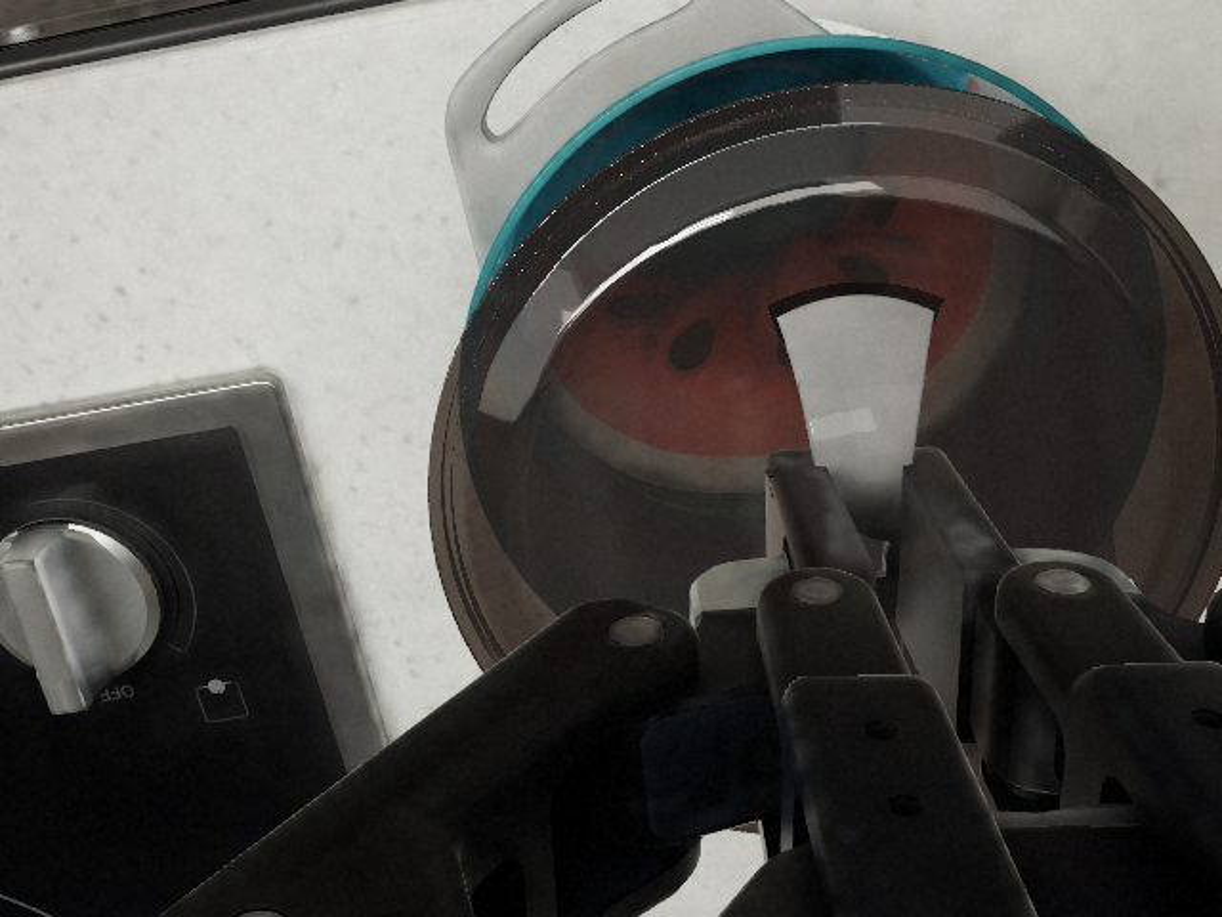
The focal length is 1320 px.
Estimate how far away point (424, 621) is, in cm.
31.9
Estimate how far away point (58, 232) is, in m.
0.28
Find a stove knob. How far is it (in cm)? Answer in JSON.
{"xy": [62, 575], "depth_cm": 29.5}
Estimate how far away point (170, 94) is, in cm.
27.1
